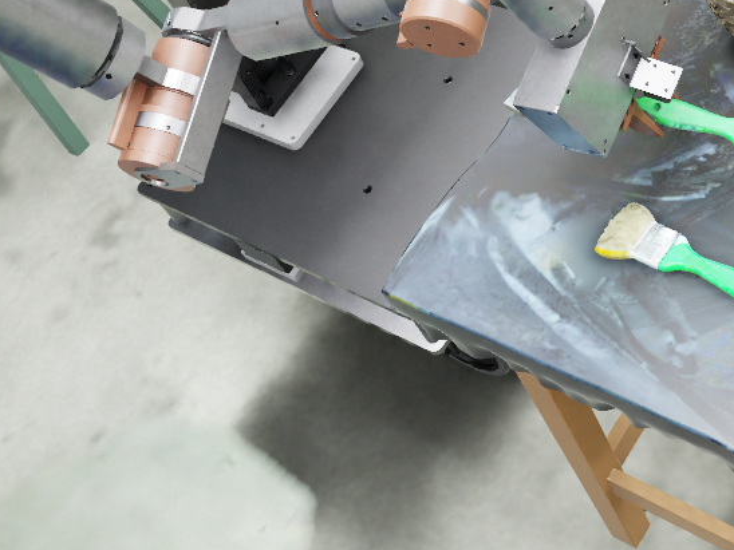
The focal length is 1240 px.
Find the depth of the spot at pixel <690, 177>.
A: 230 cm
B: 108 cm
B
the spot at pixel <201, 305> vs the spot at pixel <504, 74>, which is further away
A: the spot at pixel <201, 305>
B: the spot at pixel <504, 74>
A
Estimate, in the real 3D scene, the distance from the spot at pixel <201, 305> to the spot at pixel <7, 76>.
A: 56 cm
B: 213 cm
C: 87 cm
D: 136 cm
C
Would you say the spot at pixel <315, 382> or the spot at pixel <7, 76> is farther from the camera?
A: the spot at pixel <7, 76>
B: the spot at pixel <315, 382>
A
